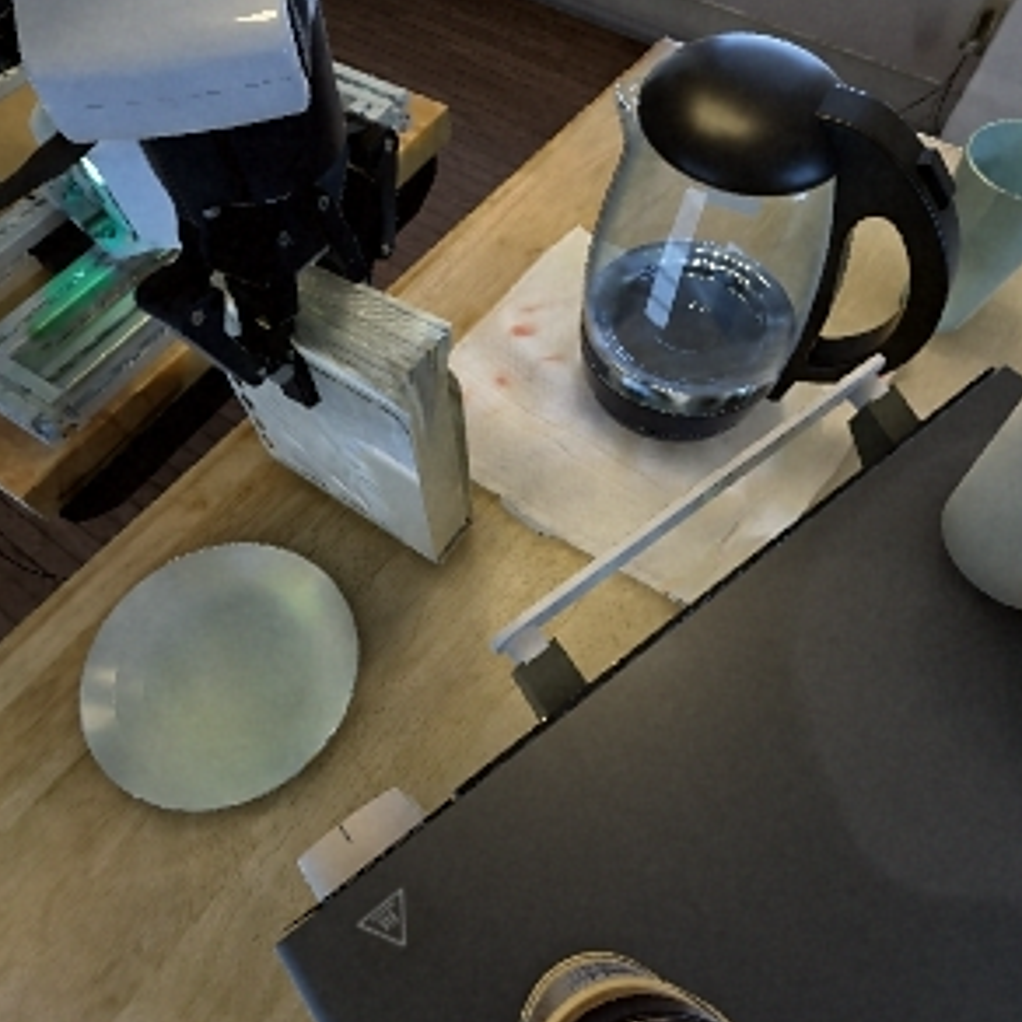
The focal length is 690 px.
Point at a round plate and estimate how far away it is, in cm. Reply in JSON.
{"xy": [166, 722], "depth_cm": 42.9}
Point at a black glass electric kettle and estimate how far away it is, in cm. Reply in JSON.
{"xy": [712, 190], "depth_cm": 34.9}
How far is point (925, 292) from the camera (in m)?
0.378
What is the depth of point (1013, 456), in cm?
20.7
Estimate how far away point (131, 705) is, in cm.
43.2
